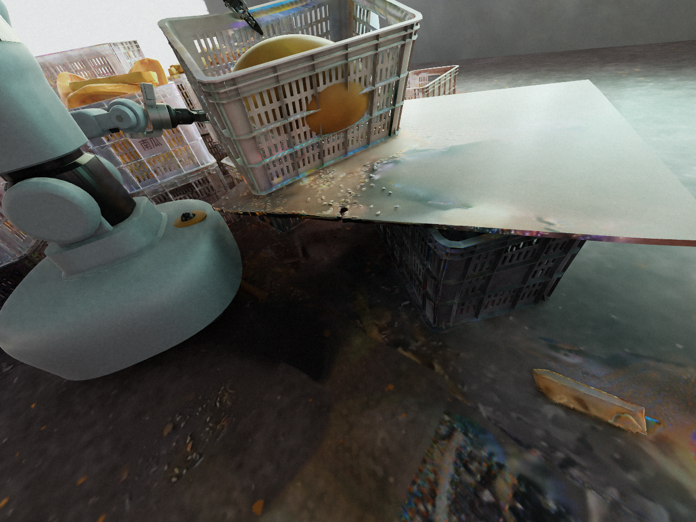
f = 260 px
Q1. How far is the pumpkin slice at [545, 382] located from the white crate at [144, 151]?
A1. 137.5 centimeters

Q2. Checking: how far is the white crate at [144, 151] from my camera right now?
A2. 95.3 centimeters

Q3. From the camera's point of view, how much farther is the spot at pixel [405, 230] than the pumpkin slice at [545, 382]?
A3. 16.7 centimeters

